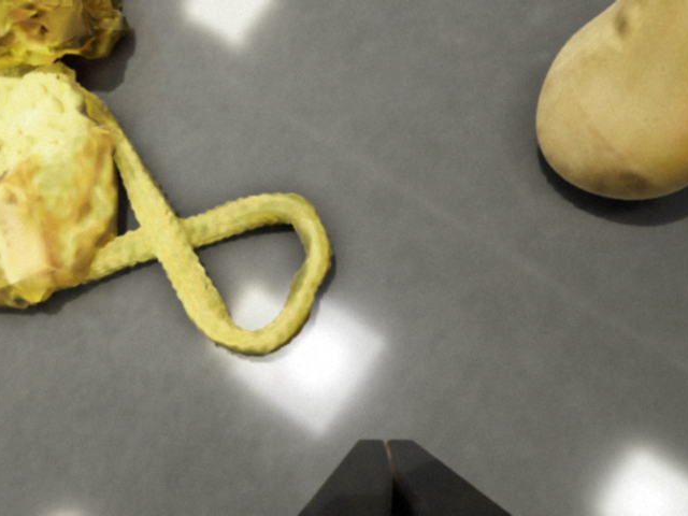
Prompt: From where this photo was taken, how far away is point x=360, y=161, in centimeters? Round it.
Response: Its depth is about 28 centimeters.

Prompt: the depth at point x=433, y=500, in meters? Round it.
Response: Approximately 0.08 meters.

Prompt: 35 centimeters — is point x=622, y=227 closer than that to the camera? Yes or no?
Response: Yes

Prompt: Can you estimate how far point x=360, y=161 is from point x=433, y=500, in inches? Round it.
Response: About 8 inches apart.

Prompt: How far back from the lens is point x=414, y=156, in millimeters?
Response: It's roughly 279 millimeters from the lens.

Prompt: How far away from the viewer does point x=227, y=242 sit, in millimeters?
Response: 274 millimeters or so.

